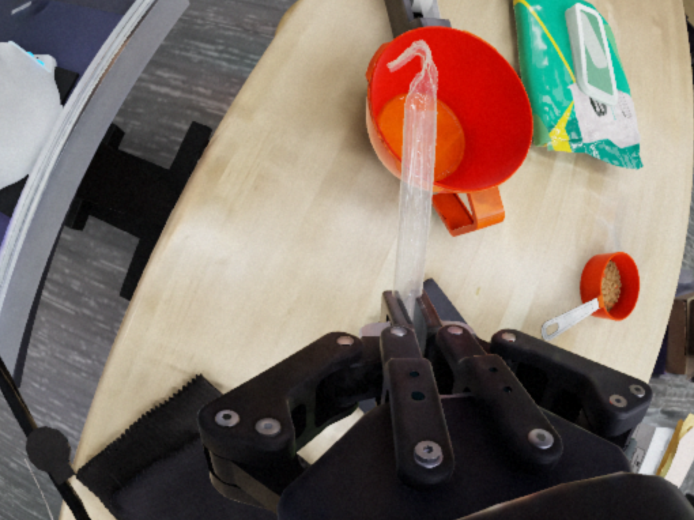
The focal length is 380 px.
farther target (the clear plastic tube near (x=422, y=184), the green wet wipes pack near (x=562, y=61)) = The green wet wipes pack.
depth of the point at (x=445, y=59) = 298 mm.
the small red measuring cup near (x=599, y=297)–the clear plastic tube near (x=422, y=184) distance = 307 mm.
